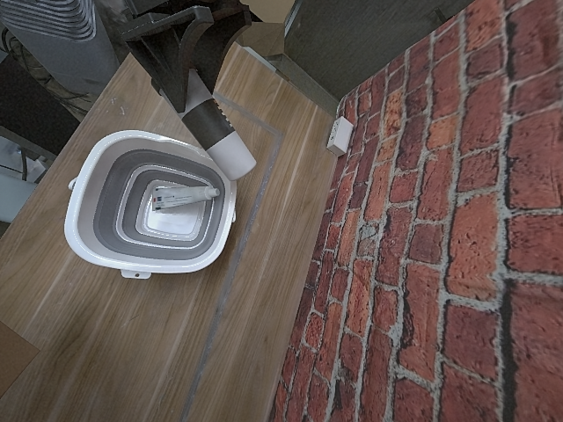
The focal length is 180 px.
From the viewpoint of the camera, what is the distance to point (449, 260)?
332mm

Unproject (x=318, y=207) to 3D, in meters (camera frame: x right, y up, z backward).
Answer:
(0.146, 0.012, -0.719)

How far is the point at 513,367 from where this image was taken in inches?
9.43

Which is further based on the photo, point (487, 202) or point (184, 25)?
point (487, 202)

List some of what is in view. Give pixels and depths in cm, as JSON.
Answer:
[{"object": "white power socket box", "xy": [340, 143], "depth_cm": 73.5}, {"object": "white toothpaste tube", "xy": [198, 194], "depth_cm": 41.6}]

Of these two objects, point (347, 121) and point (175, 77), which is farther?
point (347, 121)

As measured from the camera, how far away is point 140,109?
0.489 m

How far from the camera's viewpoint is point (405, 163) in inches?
19.70

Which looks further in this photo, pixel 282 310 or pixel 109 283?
pixel 282 310

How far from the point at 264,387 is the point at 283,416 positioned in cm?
8.4

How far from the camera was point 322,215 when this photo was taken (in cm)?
72.3

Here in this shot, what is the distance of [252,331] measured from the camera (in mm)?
567

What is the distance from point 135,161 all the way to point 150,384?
1.746ft

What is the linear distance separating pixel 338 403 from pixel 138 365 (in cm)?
48.2

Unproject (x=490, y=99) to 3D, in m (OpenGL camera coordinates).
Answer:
(0.443, 0.236, -0.390)

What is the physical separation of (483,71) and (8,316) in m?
1.135

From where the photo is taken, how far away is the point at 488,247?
0.973 feet

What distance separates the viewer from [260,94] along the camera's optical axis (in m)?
0.649
